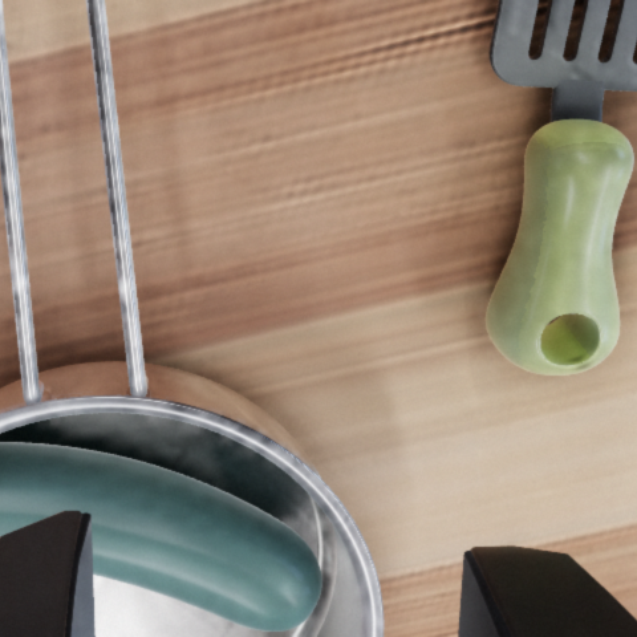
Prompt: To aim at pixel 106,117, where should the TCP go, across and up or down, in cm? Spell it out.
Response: left by two centimetres, then up by five centimetres

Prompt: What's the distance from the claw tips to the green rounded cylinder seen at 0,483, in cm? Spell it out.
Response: eight centimetres

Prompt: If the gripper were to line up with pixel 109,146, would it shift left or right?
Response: left

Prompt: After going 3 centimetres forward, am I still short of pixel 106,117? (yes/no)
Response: yes

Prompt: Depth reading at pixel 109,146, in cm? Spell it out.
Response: nineteen centimetres

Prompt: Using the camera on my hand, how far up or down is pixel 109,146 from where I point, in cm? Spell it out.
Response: up by four centimetres

